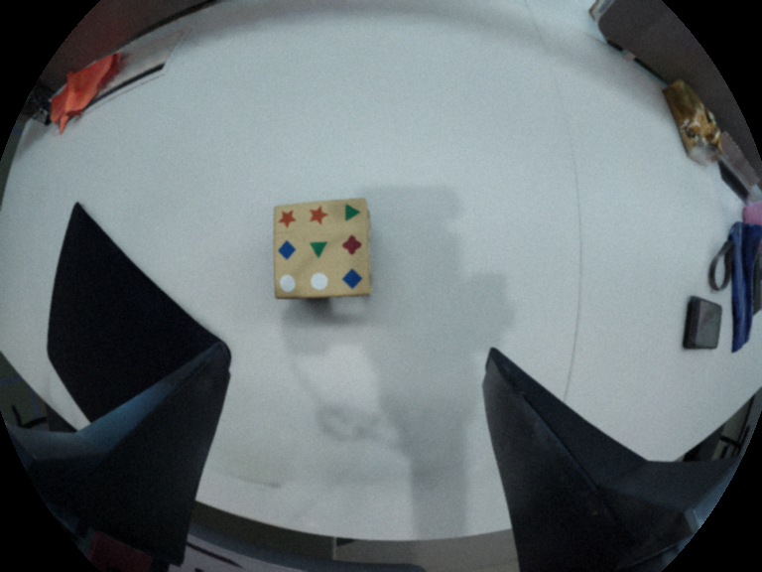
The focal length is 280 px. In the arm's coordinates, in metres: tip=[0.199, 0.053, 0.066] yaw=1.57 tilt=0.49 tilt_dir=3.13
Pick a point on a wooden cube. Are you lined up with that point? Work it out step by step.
Wooden cube: at (315, 260)
Spot straight below the gripper: (366, 320)
Error right in the image ~ -0.027 m
Error up in the image ~ 0.041 m
Image right, in the arm's axes = (cos(yaw), sin(yaw)) = (cos(1.57), sin(1.57)) = (0.001, 1.000)
Image up, in the arm's axes = (-sin(yaw), cos(yaw)) = (-1.000, 0.001)
Move = error right * image right + error up * image up = -0.027 * (0.001, 1.000) + 0.041 * (-1.000, 0.001) = (-0.041, -0.027) m
New position = tip + move = (0.199, 0.053) + (-0.041, -0.027) = (0.158, 0.026) m
Distance to move = sqrt((-0.041)**2 + (-0.027)**2) = 0.049 m
Lined up (within 0.02 m)? 0.049 >= 0.02, so no
